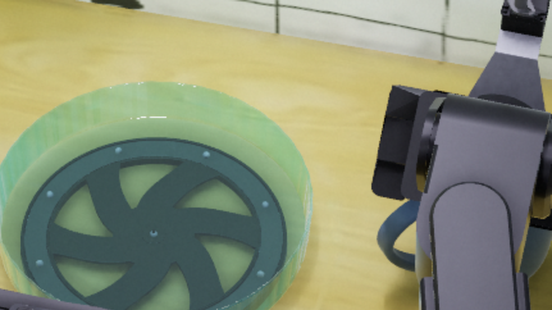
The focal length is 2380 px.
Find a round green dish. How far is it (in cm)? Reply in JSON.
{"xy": [209, 203], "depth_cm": 156.9}
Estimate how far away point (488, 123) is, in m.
1.289
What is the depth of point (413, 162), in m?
1.400
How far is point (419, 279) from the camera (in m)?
1.309
